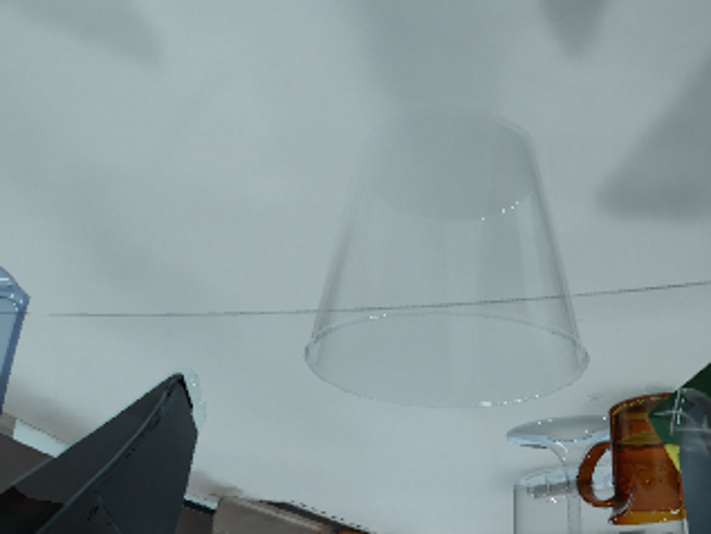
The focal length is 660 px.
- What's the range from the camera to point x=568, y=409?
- 33.8cm
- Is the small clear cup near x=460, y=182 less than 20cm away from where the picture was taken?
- yes
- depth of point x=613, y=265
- 19.6cm
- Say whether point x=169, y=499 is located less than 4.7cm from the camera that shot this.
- no
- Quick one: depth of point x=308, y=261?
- 21.1cm
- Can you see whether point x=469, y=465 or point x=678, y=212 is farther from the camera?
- point x=469, y=465
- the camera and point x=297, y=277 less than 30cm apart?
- yes
